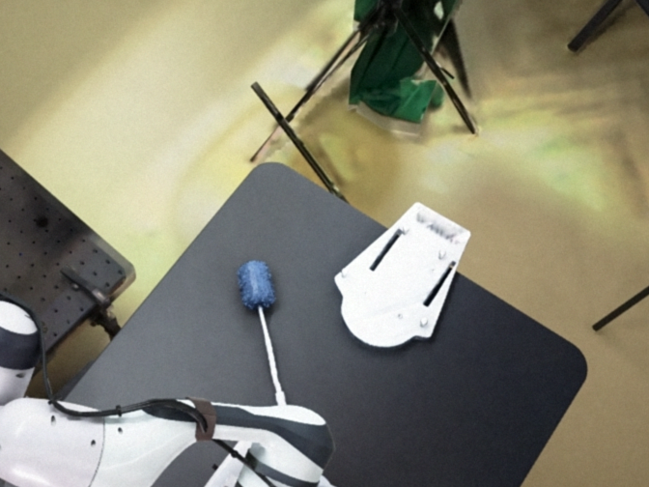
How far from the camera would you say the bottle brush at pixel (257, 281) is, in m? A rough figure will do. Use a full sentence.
Seen from the camera, the bottle brush at pixel (257, 281) lies at a depth of 1.8 m.
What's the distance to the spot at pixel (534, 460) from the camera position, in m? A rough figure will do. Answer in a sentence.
The distance from the camera to the spot at pixel (534, 460) comes out to 1.7 m.
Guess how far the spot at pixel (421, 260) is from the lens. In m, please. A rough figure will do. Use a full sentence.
Measured from the camera, the spot at pixel (421, 260) is 1.9 m away.
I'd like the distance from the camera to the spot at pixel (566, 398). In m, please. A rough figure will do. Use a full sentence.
The spot at pixel (566, 398) appears at a camera distance of 1.8 m.
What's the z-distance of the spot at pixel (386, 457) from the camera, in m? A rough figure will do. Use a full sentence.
From where the picture was taken, the spot at pixel (386, 457) is about 1.7 m away.
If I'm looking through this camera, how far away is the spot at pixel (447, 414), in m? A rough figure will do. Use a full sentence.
The distance between the lens and the spot at pixel (447, 414) is 1.8 m.
